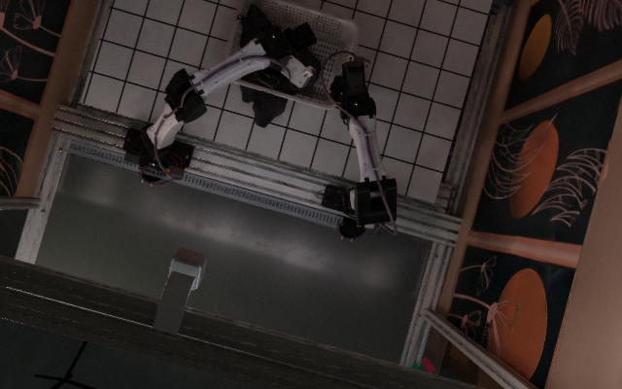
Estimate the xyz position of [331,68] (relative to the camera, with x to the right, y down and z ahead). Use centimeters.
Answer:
(6.3, -37.7, 171.0)

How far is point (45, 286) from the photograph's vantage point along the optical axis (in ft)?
2.35

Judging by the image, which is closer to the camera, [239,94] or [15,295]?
[15,295]

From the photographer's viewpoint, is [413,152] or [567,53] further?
[413,152]

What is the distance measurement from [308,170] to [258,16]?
473 mm

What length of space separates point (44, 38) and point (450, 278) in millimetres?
1307

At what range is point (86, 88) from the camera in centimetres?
169.4

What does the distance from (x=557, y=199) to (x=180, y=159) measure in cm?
104.2

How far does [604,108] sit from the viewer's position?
41.60 inches

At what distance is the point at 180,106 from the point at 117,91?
456mm

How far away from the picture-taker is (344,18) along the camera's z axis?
1.61 m

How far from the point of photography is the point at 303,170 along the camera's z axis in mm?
1731

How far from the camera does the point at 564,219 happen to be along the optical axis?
1.09 m

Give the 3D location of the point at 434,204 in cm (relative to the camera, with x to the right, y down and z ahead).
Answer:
(38.0, 3.1, 175.2)

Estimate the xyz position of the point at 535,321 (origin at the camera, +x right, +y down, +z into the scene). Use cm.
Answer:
(43.0, 24.2, 109.1)

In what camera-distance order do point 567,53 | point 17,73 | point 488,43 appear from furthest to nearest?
point 488,43 > point 17,73 > point 567,53

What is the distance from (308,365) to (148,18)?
132.4cm

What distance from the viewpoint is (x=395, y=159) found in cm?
172.0

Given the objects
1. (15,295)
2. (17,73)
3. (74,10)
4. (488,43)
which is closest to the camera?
(15,295)

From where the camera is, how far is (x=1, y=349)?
243.6 centimetres

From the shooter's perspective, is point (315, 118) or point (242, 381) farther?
point (315, 118)

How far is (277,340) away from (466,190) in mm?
1197

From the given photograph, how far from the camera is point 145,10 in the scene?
5.591ft
